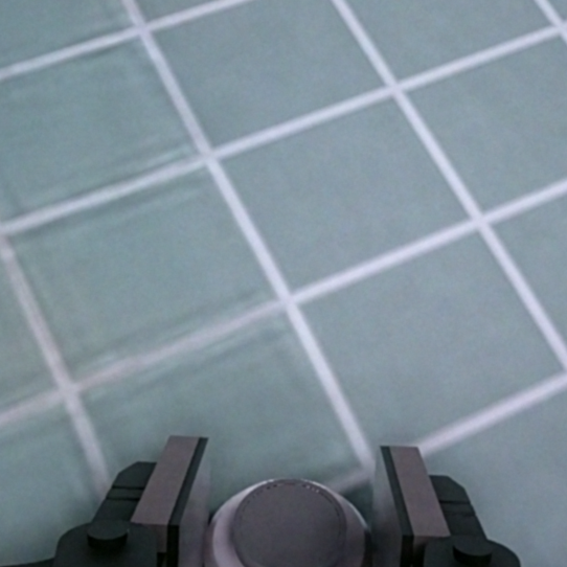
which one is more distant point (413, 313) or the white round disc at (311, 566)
point (413, 313)
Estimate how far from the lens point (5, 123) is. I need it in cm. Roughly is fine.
20 cm
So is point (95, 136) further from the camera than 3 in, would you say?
yes
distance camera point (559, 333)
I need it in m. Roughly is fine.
0.18 m
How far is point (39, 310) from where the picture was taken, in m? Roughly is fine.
0.18 m
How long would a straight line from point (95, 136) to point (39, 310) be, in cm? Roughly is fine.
4 cm
